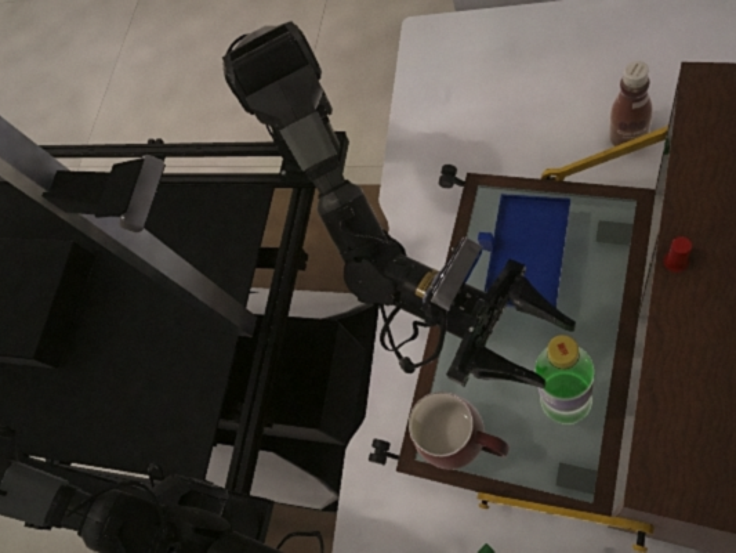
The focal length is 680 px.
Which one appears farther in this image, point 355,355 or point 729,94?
point 355,355

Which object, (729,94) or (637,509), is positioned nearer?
(637,509)

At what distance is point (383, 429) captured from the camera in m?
0.992

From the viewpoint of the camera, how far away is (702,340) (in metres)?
0.602

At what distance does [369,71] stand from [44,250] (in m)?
1.272

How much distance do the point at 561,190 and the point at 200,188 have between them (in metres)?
0.653

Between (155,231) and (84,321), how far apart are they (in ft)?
0.666

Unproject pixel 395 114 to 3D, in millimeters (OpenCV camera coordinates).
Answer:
(49, -289, 1204)

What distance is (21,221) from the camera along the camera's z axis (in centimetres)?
135.5

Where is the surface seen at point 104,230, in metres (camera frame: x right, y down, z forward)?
(-0.298, -0.052, 0.765)

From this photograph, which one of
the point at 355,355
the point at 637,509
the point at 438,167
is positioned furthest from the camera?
the point at 355,355

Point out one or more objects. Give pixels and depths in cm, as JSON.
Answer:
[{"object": "green soda bottle", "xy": [572, 405], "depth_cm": 75.4}, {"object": "yellow bar", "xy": [637, 145], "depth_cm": 87.2}, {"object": "brown drink bottle", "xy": [634, 101], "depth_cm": 95.0}, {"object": "red cup", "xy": [446, 437], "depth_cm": 89.6}, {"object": "peg", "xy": [681, 256], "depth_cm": 60.6}]

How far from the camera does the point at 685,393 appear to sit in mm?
589

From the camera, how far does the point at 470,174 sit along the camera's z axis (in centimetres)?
104.5

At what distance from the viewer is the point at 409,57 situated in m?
1.244

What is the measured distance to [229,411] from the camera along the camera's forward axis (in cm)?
111.5

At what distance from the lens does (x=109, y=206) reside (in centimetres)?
65.7

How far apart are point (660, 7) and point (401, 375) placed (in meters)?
0.756
